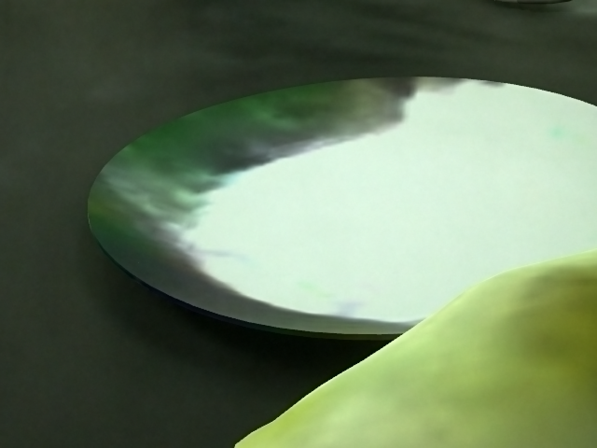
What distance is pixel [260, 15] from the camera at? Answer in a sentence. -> From where the picture was taken, pixel [260, 15] is about 87.0 centimeters away.
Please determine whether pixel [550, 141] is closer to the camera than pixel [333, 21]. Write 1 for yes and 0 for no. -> 1
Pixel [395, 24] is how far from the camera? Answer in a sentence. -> From the look of it, pixel [395, 24] is 84.9 centimeters from the camera.
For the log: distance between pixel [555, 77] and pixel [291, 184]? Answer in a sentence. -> The direct distance between pixel [555, 77] and pixel [291, 184] works out to 13.7 centimeters.
